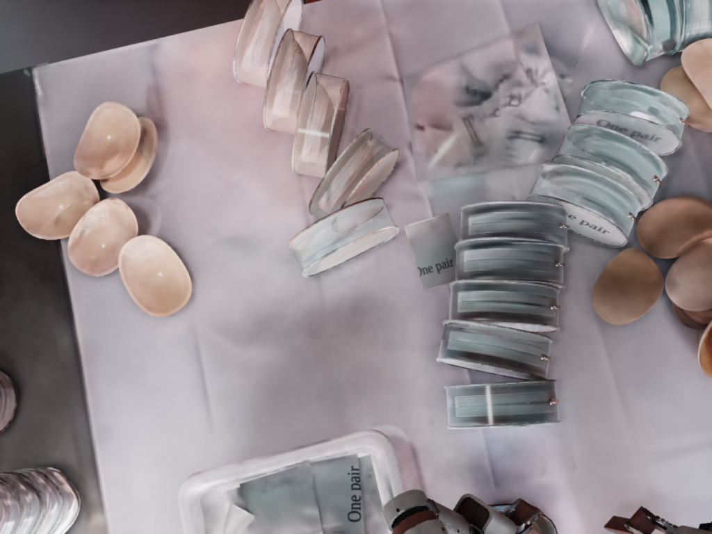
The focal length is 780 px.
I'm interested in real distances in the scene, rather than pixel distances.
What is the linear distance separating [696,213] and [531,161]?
0.26 m

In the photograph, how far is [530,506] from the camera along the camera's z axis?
93.4 cm

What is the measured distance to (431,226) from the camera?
4.054ft

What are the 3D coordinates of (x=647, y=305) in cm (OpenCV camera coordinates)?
(44.0, 5.8, 117.1)

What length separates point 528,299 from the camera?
110.2 centimetres

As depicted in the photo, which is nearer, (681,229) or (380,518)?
(380,518)

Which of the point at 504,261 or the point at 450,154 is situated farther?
the point at 450,154

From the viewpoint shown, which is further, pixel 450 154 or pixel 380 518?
pixel 450 154

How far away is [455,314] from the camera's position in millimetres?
1132

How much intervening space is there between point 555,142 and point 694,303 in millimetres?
327

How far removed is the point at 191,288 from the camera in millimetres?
1215

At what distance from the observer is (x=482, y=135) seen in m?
1.23

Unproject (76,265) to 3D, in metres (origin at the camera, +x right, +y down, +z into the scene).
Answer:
(-0.442, -0.003, 1.224)

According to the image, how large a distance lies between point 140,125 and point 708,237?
908 millimetres

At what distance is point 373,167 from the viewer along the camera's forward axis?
1.14 m

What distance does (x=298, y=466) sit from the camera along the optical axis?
3.543ft

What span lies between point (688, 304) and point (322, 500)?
61.7cm
